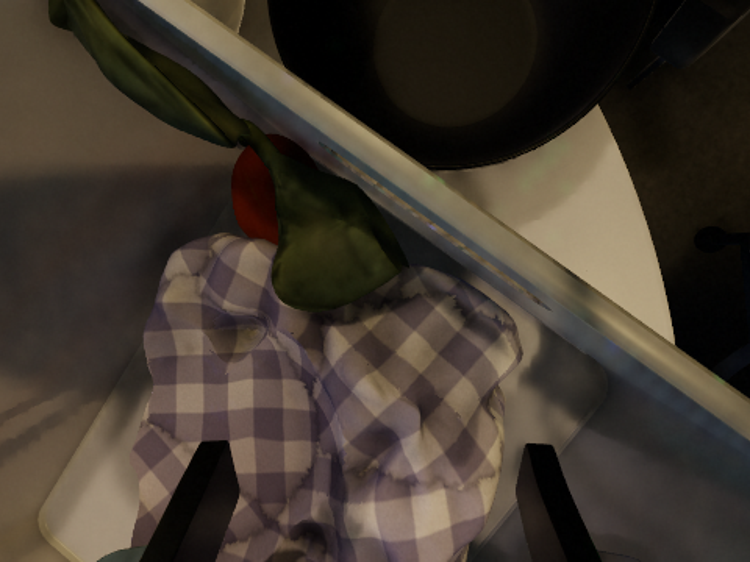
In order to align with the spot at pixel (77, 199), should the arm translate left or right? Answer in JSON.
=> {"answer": "left"}
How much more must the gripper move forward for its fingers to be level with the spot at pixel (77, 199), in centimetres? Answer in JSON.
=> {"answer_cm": 9.1}
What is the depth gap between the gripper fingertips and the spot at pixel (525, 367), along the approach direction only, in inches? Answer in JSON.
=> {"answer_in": 4.4}
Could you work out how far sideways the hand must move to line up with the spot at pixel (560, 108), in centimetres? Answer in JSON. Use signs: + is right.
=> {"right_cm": 9.1}
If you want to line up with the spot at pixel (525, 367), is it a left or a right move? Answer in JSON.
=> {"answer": "right"}
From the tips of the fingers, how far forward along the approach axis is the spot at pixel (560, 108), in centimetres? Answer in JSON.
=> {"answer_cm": 14.7}
